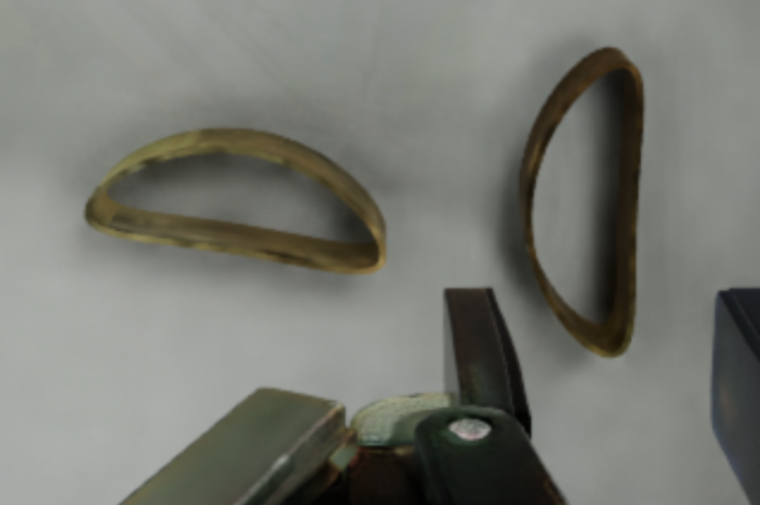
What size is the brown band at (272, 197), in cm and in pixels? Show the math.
True size ≈ 4.8 cm
Edges: (109, 171), (383, 215)
Size in the image = √((383 - 109)² + (215 - 171)²) = 278 px
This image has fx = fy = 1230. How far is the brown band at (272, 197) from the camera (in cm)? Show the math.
Depth = focal length × true size / size in the image = 1230 × 4.8 / 278 = 21.2 cm
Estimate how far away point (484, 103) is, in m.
0.216
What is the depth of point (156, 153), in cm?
20.9
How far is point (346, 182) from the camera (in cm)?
21.4
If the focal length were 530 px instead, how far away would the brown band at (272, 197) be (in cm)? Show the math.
Depth = focal length × true size / size in the image = 530 × 4.8 / 278 = 9.2 cm
